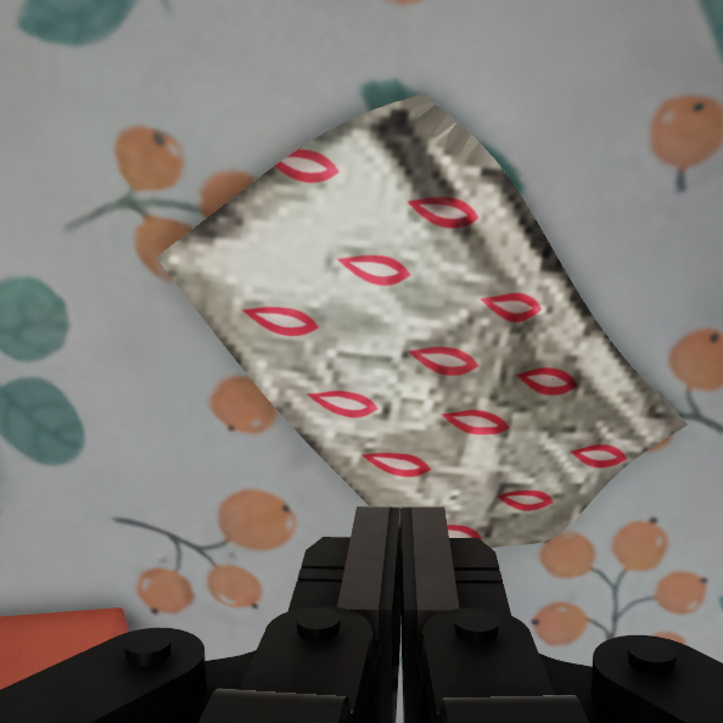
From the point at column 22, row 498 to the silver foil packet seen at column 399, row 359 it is 15.0 centimeters.
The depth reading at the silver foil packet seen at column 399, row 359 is 32.4 centimeters.
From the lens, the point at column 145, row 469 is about 35.7 centimeters away.
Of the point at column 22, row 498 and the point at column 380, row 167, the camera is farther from the point at column 22, row 498.
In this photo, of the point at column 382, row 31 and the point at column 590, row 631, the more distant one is the point at column 590, row 631.
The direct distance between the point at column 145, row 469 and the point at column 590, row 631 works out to 17.9 centimeters.
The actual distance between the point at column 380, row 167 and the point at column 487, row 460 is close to 10.7 centimeters.
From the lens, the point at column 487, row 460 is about 34.0 centimeters away.
